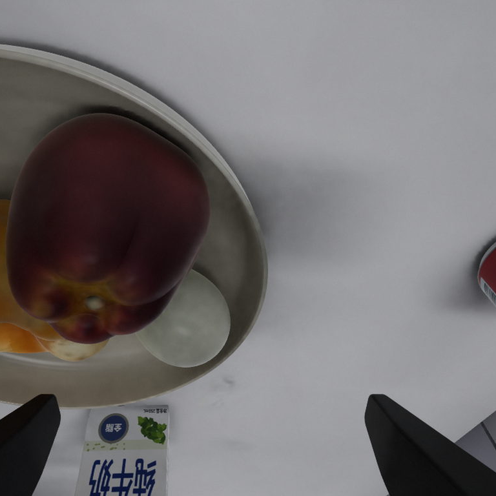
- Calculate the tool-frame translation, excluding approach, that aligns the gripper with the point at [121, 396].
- left by 6 cm; down by 11 cm
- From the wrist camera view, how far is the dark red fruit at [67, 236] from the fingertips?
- approx. 6 cm
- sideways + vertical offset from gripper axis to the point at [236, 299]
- right by 1 cm; down by 4 cm
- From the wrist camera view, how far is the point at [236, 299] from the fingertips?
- approx. 11 cm
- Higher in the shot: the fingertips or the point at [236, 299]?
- the point at [236, 299]
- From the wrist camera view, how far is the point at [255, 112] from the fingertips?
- approx. 12 cm
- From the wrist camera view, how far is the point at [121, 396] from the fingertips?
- approx. 16 cm
